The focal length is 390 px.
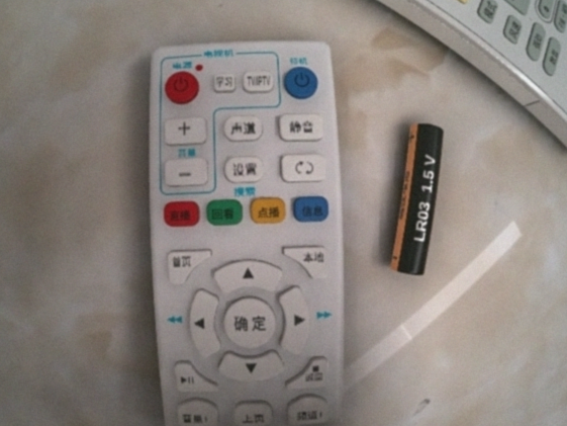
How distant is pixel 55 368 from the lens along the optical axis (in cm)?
10.5

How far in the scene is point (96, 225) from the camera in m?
0.106

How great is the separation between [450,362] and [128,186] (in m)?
0.118

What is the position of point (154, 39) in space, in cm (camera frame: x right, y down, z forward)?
(-3.9, -5.4, 10.7)

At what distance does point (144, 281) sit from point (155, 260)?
0.070 ft

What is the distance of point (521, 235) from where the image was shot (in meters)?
0.118

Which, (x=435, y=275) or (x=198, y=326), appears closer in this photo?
(x=198, y=326)

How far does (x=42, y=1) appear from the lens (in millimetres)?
103

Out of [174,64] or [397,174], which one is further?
[397,174]

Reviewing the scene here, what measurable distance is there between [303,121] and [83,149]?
0.067m

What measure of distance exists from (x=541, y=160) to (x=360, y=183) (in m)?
0.072

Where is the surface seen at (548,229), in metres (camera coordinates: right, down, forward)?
(0.097, 0.005, 0.119)

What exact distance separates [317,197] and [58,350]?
0.095 m

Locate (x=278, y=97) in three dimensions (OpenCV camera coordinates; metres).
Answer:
(-0.001, -0.029, 0.095)

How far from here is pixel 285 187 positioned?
9.4 centimetres

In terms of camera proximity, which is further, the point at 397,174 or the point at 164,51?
the point at 397,174

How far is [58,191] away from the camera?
0.105m

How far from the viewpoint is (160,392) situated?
10.9cm

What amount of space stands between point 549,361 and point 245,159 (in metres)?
0.137

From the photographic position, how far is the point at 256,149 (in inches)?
3.70

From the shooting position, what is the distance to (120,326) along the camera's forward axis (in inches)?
4.23
